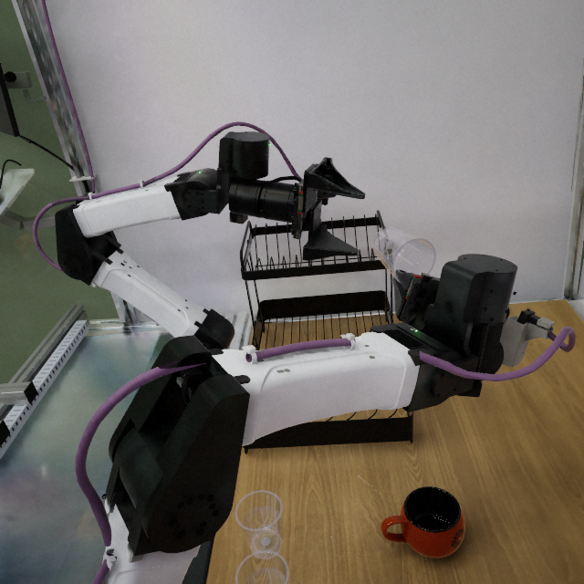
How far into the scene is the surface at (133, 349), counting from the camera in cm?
123.4 cm
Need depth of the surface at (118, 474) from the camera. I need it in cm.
40.0 cm
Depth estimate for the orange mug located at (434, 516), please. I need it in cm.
75.0 cm
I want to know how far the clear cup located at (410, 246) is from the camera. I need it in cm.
74.0 cm
